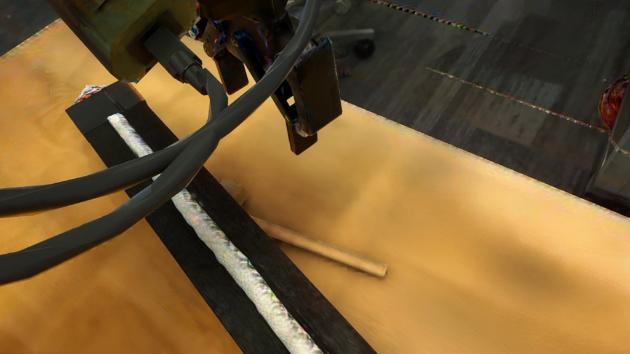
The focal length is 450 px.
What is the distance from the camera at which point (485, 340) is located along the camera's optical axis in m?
0.350

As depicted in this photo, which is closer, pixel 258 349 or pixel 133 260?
pixel 258 349

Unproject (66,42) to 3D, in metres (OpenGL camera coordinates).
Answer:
(-0.352, 0.191, -0.637)

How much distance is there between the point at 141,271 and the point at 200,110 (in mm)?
205

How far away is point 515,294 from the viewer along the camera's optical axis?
0.369 meters

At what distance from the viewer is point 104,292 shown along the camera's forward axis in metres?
0.404

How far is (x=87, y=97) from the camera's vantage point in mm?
483

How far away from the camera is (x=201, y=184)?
1.290 ft

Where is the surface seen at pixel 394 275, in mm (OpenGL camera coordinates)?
(69, -85, -388)

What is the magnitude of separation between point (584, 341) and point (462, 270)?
100mm

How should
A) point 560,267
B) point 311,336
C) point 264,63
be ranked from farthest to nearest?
point 560,267, point 311,336, point 264,63

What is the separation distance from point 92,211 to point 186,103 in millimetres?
165

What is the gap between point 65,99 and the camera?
1.851ft

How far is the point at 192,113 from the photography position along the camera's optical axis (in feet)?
1.735

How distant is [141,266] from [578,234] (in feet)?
1.289

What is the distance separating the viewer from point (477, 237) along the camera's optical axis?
402 mm

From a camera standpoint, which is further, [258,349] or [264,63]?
[258,349]
